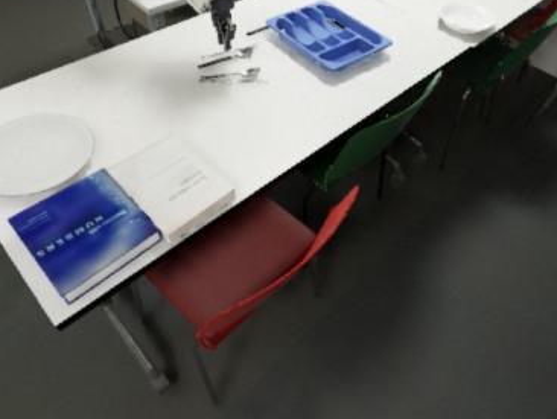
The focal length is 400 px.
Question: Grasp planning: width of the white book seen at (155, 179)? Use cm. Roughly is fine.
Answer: 18 centimeters, roughly.

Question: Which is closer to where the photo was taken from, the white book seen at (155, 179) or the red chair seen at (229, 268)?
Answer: Looks like the white book.

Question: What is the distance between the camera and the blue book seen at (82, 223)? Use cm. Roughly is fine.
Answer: About 82 centimeters.

